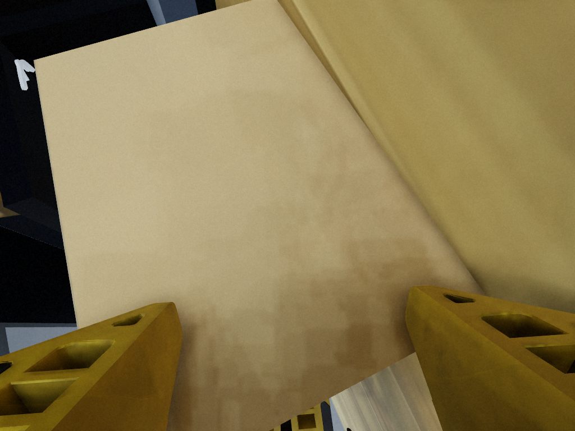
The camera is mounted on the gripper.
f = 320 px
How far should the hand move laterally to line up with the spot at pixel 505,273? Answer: Approximately 6 cm right.
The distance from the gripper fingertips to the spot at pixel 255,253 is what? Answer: About 3 cm straight-line.
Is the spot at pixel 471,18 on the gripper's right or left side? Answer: Right, that's it.
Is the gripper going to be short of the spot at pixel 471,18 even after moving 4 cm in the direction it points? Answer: No.
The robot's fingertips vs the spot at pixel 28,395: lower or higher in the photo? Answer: In the photo, the robot's fingertips appear higher than the spot at pixel 28,395.
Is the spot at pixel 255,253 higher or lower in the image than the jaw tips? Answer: In the image, the spot at pixel 255,253 appears higher than the jaw tips.
